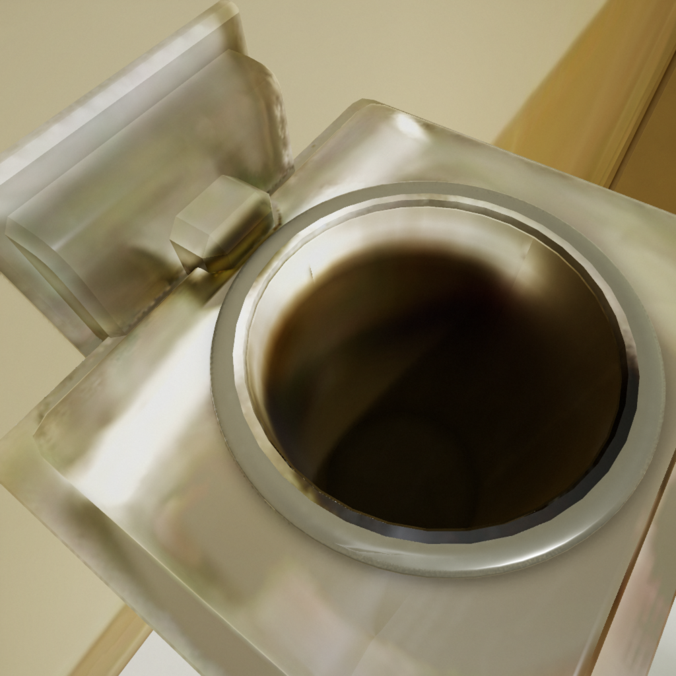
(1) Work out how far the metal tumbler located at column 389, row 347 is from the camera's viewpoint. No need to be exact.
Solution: 13 centimetres
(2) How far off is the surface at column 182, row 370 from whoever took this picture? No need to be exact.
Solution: 8 centimetres
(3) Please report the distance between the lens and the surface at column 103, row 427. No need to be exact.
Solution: 8 centimetres
